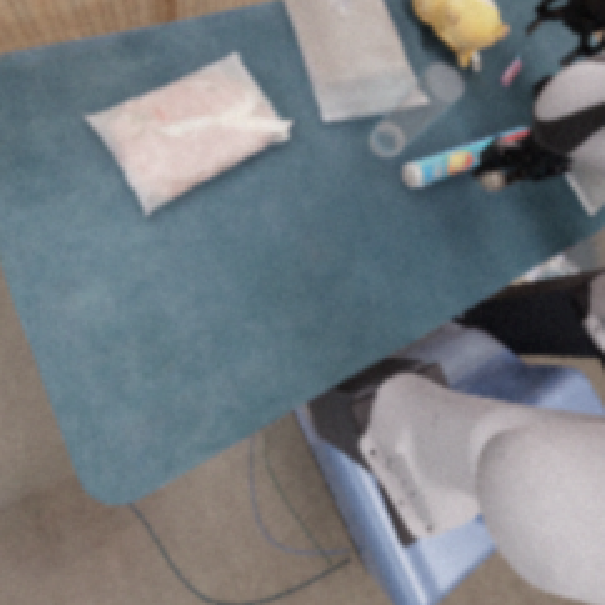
Q1. Compute the norm of the vector from the yellow plush toy at (453, 13) to the grey frosted zip bag at (348, 38). I need it in centimetres.
A1. The distance from the yellow plush toy at (453, 13) to the grey frosted zip bag at (348, 38) is 20.5 centimetres.

Q2. Find the real distance, not the image one, between the point at (178, 173) and the clear bottle at (441, 96). I need it in centimetres.
A2. From the point at (178, 173) to the clear bottle at (441, 96) it is 41.1 centimetres.

Q3. depth check: the grey frosted zip bag at (348, 38) vs the clear bottle at (441, 96), which is farther
A3. From the camera's viewpoint, the farther of the grey frosted zip bag at (348, 38) and the clear bottle at (441, 96) is the grey frosted zip bag.

Q4. I'd like the distance from the camera to the yellow plush toy at (453, 13). I need it in centimetres.
A4. The depth of the yellow plush toy at (453, 13) is 66.4 centimetres.

Q5. What's the range from the camera to the point at (536, 381) (centimetres)?
A5. The picture puts the point at (536, 381) at a depth of 76.3 centimetres.

Q6. The point at (473, 253) is further than the point at (151, 338) by how much (centimetres)?
A6. Subtracting the depth of the point at (151, 338) from that of the point at (473, 253) gives 16.8 centimetres.

Q7. I want to know how far the point at (186, 176) is from the camera. I need it in centimetres.
A7. Seen from the camera, the point at (186, 176) lies at a depth of 57.6 centimetres.

